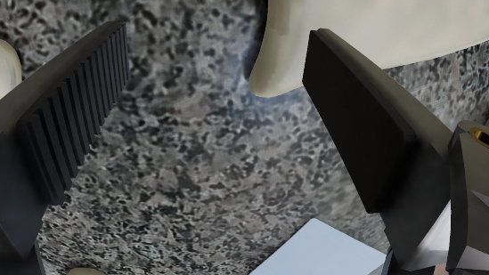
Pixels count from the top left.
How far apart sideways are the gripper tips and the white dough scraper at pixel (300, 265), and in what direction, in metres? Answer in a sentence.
The lateral move that lines the hand up with the white dough scraper at pixel (300, 265) is 0.072 metres right.

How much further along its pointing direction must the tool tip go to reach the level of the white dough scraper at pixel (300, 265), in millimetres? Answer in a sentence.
Ignoring sideways offset, the white dough scraper at pixel (300, 265) is ahead of the fingertips along the gripper's axis by 31 millimetres.

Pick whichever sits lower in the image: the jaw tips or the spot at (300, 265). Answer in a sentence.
In the image, the spot at (300, 265) appears lower than the jaw tips.

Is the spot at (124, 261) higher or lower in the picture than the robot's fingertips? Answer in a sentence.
The spot at (124, 261) is lower in the picture.

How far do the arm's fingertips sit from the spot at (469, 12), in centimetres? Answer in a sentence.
The gap between the jaw tips and the spot at (469, 12) is about 14.1 centimetres.

